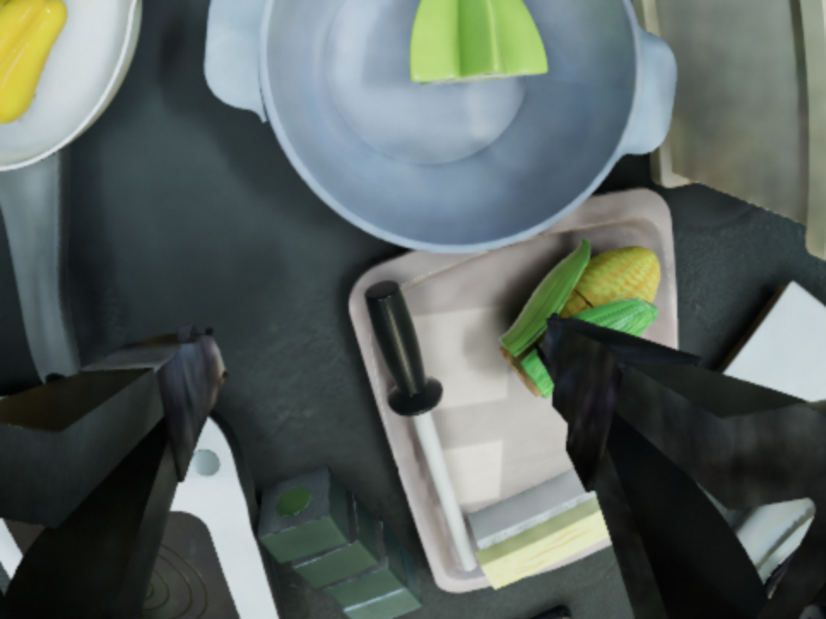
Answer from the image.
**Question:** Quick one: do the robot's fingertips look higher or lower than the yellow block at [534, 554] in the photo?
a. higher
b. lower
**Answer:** a

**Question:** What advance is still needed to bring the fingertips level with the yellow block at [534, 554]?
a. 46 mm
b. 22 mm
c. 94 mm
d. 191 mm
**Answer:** c

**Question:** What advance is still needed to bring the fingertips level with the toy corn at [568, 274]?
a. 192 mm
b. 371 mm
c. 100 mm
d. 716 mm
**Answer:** c

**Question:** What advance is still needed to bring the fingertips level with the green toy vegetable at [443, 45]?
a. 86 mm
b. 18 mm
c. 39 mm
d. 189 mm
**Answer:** a

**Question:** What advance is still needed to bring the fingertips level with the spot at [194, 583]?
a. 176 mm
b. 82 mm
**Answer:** b

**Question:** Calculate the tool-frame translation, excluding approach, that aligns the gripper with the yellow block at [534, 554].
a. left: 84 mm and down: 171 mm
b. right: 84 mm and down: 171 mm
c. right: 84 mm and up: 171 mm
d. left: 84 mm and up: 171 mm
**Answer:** b

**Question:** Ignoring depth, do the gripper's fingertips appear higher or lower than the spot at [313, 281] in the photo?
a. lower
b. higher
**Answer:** a

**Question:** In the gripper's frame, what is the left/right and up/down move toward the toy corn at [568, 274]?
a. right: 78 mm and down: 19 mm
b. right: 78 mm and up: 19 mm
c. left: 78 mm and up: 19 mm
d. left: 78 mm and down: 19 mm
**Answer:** a

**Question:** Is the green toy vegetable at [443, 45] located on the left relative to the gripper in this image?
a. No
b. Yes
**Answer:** a

